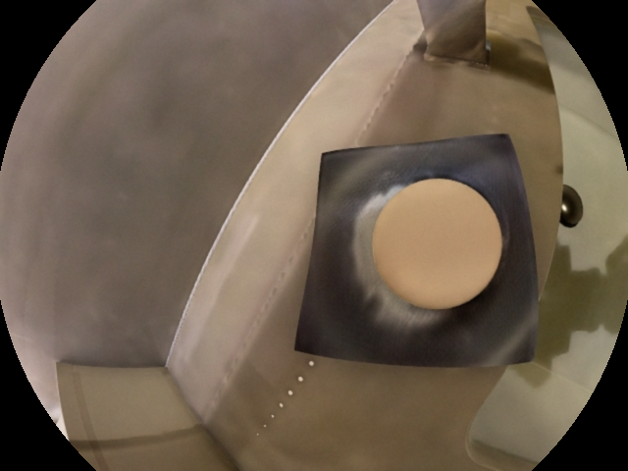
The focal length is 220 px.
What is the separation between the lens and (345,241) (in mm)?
90

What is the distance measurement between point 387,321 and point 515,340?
48 mm

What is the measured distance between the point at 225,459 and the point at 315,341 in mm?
140

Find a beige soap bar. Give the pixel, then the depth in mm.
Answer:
(412, 253), 70 mm

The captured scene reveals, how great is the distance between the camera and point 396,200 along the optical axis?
0.079m

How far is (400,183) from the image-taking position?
8.7 centimetres

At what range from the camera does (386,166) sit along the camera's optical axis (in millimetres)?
89

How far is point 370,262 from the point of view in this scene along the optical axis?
0.086 metres

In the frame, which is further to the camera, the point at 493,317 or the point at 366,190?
the point at 366,190

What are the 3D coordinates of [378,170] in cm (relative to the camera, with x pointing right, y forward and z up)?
(2.8, 9.0, 2.8)

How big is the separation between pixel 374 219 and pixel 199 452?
0.631 feet

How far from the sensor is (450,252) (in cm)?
6.3

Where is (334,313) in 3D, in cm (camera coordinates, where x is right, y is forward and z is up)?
(0.8, 7.9, -2.9)

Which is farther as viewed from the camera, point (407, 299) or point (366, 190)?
point (366, 190)

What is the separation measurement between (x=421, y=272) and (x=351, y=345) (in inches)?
1.40

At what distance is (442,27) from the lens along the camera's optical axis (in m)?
0.082

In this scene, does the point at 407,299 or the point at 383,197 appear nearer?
the point at 407,299

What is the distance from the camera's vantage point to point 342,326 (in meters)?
0.076
